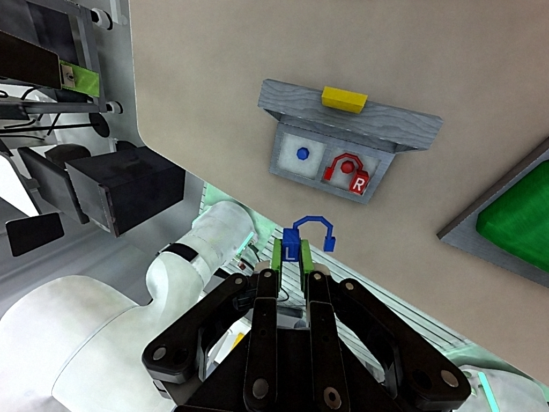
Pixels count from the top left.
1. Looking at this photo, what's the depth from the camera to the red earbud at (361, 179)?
20.8 centimeters
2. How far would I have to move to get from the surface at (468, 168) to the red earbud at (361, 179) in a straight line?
11.3 centimeters
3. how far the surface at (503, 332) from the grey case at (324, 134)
40.6 centimeters
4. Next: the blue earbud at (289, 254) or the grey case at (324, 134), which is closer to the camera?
the blue earbud
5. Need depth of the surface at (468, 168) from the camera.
19.5 centimeters
